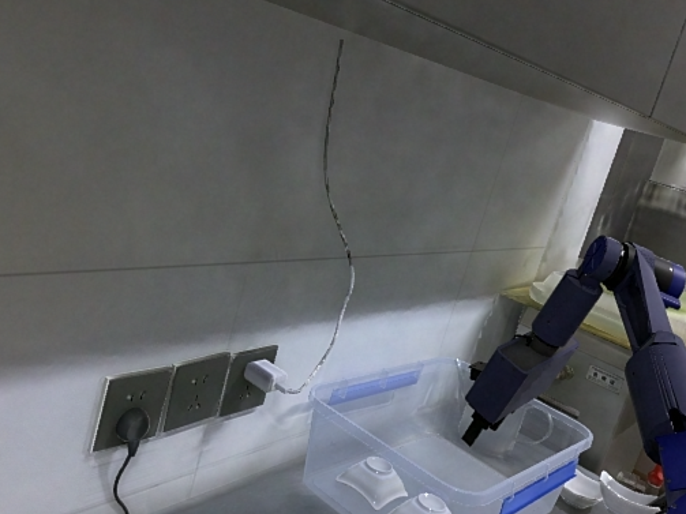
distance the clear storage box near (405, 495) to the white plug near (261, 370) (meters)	0.237
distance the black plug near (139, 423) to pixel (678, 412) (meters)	0.525
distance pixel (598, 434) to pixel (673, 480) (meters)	0.852
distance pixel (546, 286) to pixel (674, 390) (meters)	0.826
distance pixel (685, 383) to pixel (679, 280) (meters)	0.208
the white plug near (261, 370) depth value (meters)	0.912
